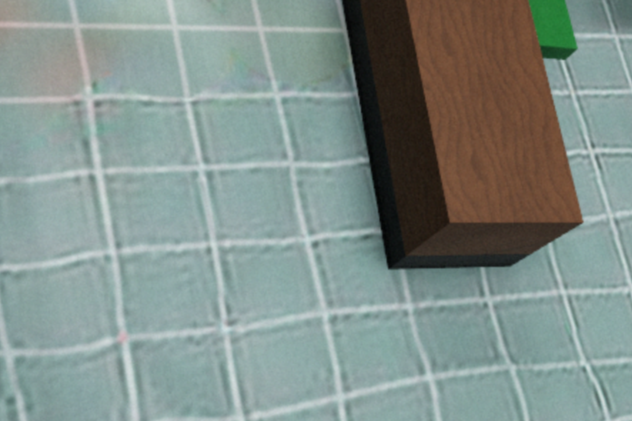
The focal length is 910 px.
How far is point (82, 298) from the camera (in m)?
0.387
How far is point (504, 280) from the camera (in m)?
0.473
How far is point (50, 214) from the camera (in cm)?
39.4
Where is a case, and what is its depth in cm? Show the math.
Pixel: (488, 132)
Edge pixels: (359, 105), (546, 74)
Span in pixels = √((546 − 359)² + (105 − 74)²) = 190 px
Real span ≈ 9.5 cm
Distance = focal length × real span / span in pixels = 910 × 9.5 / 190 = 45.5 cm
